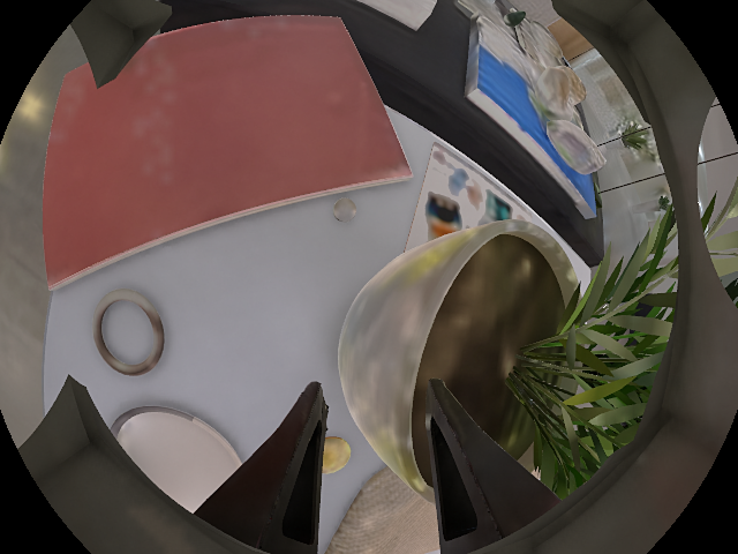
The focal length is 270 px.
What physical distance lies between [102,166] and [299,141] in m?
0.19

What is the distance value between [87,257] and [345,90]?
0.969 feet

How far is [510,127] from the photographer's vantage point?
403mm

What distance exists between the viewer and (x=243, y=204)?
7.74 inches

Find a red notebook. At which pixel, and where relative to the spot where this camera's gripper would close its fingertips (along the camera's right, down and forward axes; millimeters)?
[180, 172], offset (-158, -130, 76)

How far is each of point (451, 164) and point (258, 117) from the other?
0.23m

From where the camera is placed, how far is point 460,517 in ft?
0.21

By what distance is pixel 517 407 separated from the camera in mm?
146

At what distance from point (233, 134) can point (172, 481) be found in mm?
325

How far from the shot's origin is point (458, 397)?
124 millimetres

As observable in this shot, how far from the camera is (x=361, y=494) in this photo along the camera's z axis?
226 mm

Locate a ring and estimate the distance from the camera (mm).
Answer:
(100,313), 142 mm

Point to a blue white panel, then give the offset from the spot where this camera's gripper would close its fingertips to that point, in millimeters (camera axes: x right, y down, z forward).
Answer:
[541,130], offset (358, -349, 328)

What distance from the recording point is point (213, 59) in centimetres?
18.1

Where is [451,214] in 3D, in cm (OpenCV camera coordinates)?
(9.5, -7.3, 29.7)

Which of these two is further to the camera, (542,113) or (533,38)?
(533,38)

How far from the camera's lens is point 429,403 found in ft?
0.30

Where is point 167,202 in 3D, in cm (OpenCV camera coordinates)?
(-16.2, -6.0, 17.0)

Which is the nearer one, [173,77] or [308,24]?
[173,77]

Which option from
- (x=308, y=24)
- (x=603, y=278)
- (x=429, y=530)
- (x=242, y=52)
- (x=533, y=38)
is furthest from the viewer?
(x=533, y=38)
